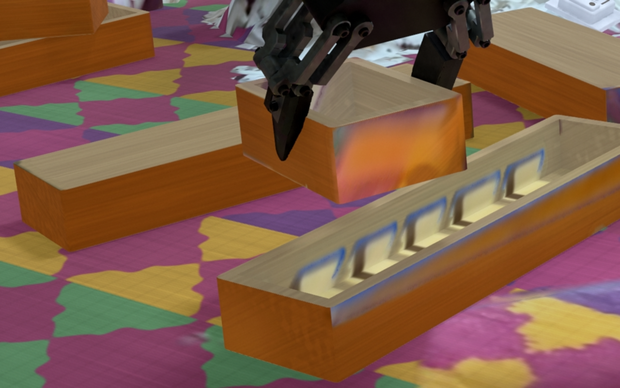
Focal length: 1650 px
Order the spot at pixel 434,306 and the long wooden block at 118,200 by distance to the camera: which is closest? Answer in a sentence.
The spot at pixel 434,306 is the nearer one.
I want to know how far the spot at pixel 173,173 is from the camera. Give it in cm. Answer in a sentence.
The spot at pixel 173,173 sits about 100.1 cm away.
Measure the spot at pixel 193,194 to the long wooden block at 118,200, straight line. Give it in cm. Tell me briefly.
Around 5.0 cm.
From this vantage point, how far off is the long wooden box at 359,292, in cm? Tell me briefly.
Close to 77.9 cm.
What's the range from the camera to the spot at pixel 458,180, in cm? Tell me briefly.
Roughly 94.2 cm from the viewpoint.
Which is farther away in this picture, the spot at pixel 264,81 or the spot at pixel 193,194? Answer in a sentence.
The spot at pixel 193,194 is more distant.
